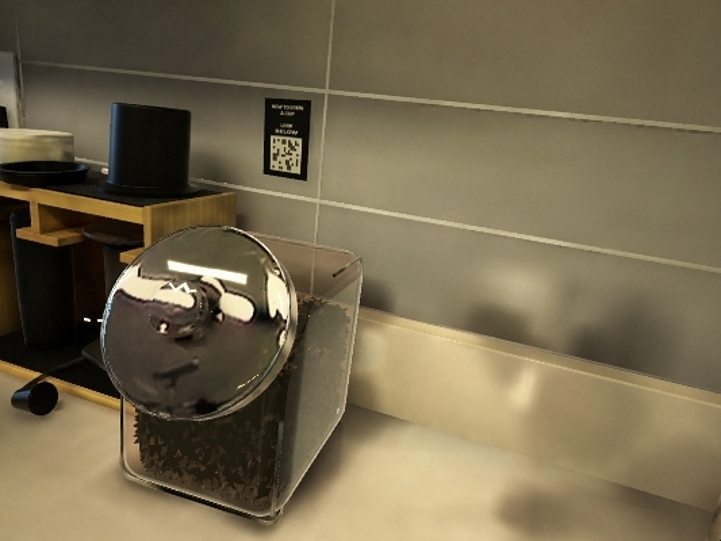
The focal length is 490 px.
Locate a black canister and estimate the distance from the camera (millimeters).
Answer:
[161, 171], 436 millimeters

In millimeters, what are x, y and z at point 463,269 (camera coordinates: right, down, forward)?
(96, -1, 459)

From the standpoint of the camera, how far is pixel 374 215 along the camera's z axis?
1.572 ft

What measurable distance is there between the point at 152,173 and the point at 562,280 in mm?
368

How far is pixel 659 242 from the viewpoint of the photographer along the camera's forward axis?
0.39 meters

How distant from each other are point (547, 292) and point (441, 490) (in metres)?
0.19

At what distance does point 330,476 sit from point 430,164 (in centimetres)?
28.2

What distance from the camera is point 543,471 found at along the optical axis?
0.43 metres

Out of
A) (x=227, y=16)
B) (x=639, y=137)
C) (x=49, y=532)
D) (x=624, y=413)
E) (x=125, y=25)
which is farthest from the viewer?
(x=125, y=25)

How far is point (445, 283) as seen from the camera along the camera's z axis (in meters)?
0.47

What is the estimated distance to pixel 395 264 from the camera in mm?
483

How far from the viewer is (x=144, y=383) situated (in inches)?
11.96

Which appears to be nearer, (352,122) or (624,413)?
(624,413)

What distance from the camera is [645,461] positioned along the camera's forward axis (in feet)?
1.36

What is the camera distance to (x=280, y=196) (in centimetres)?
51.2

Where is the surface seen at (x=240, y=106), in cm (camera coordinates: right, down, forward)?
(-12.2, -16.7, 50.5)

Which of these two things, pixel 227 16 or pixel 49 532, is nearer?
pixel 49 532

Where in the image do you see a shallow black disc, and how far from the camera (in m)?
[6,172], 0.424 m

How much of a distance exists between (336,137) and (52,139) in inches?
11.34
